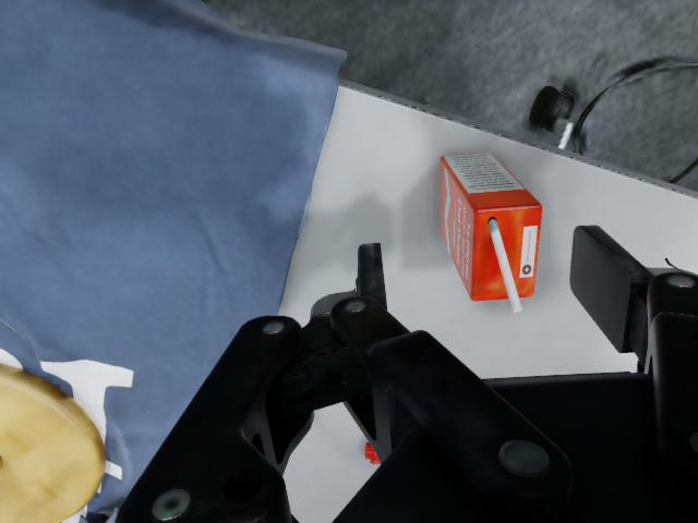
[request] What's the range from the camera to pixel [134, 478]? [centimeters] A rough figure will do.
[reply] That's 42 centimeters.
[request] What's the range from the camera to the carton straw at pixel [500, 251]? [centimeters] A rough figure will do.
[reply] That's 24 centimeters.
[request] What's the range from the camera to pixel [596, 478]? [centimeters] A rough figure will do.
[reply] That's 8 centimeters.
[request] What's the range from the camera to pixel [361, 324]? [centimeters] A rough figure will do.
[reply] That's 12 centimeters.
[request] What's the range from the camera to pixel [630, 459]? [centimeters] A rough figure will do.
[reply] That's 8 centimeters.
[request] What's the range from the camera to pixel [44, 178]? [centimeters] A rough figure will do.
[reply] That's 32 centimeters.
